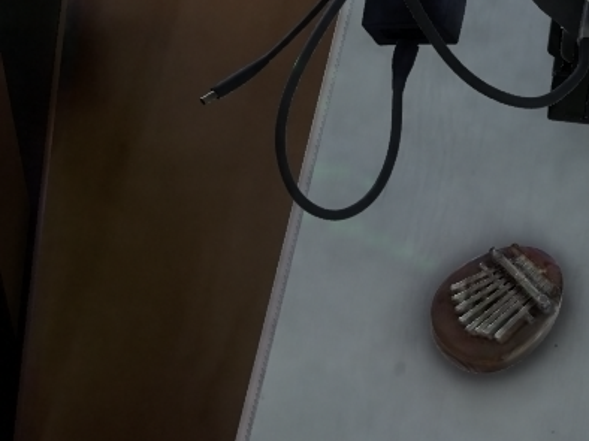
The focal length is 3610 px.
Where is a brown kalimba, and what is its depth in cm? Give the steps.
Location: (491, 310)
Opposite edges: (445, 357), (549, 254)
Span in pixels = sqrt((549 - 445)^2 + (357 - 254)^2) = 146 px
Actual span ≈ 7.4 cm
Distance = focal length * actual span / span in pixels = 3610 * 7.4 / 146 = 183.0 cm
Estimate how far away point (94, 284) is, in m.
2.484
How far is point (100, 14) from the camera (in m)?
2.572
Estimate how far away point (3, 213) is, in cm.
221.1
